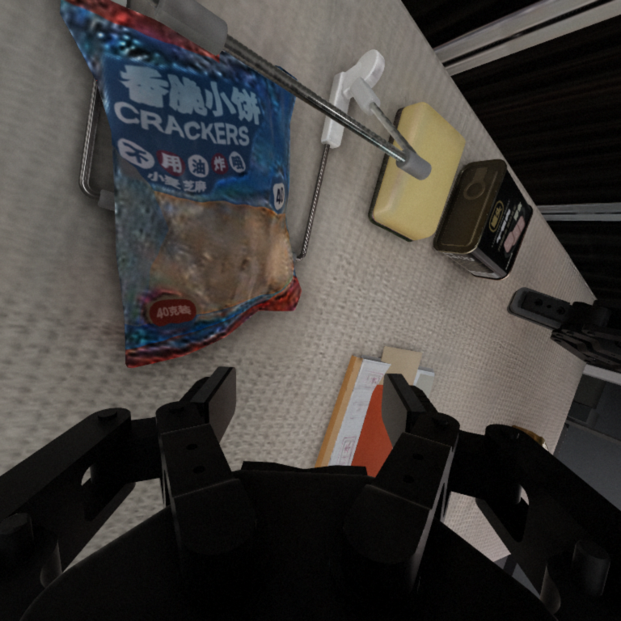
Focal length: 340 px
Which of the spot at pixel (438, 441) or the notebook at (358, 380) is the shorter distance from the camera?
Answer: the spot at pixel (438, 441)
Which of the spot at pixel (221, 318) or the black container at (484, 218) is the shorter distance from the camera?
Answer: the spot at pixel (221, 318)
Which of the spot at pixel (235, 305) or the spot at pixel (352, 416) is the shorter distance from the camera?
Answer: the spot at pixel (235, 305)
